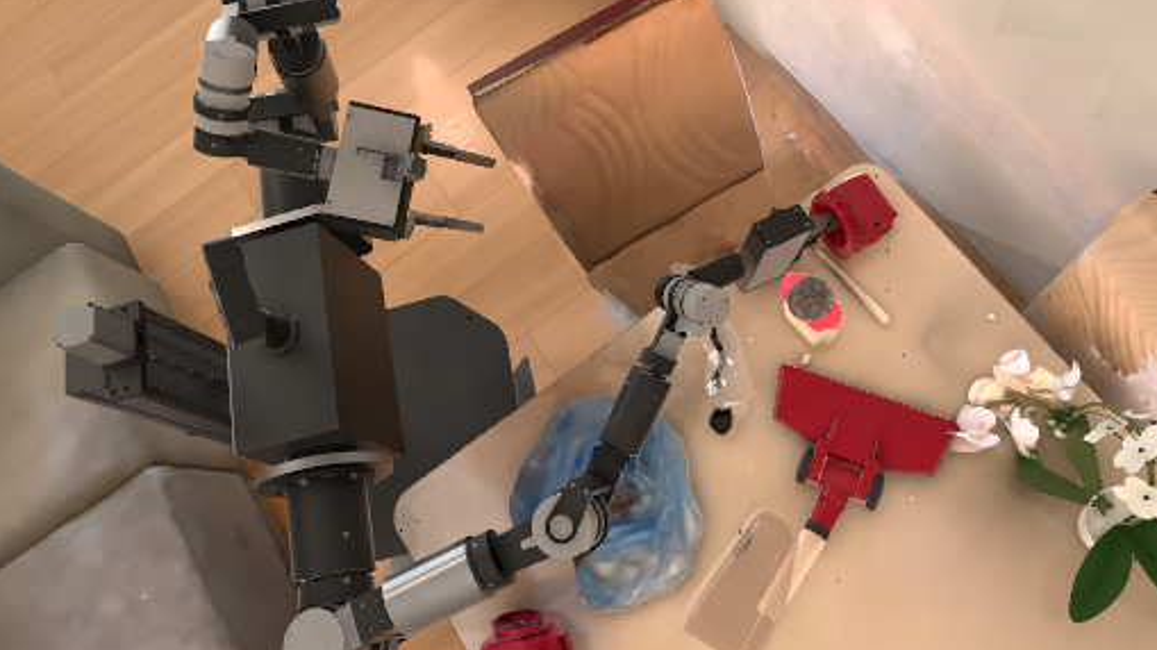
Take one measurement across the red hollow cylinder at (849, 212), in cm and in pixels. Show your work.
Real size ~ 10.5 cm
Edge pixels: (831, 188), (873, 245)
Size in pixels = sqrt((873 - 831)**2 + (245 - 188)**2) = 71 px
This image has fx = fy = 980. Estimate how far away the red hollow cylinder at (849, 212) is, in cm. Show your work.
Distance from the camera = focal length * real size / size in pixels = 980 * 10.5 / 71 = 144.9 cm
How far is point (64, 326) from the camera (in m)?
1.294
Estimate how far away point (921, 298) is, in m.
1.474
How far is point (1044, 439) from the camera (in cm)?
137.1
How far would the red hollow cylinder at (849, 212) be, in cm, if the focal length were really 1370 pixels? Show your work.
Distance from the camera = focal length * real size / size in pixels = 1370 * 10.5 / 71 = 202.6 cm
